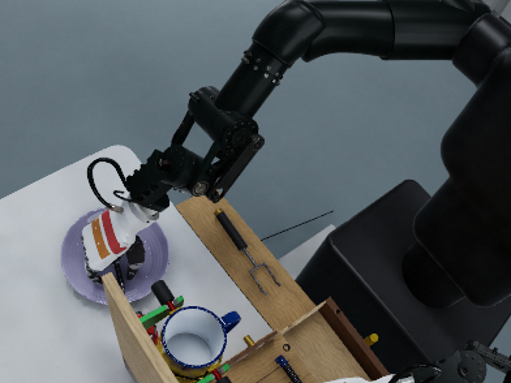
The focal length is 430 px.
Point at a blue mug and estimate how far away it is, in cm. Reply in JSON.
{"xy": [194, 332], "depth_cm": 53.5}
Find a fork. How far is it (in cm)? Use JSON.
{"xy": [232, 231], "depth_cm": 82.3}
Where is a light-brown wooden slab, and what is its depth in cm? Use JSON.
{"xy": [284, 302], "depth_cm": 78.4}
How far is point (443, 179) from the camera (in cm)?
211.3
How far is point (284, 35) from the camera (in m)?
0.489
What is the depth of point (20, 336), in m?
0.648
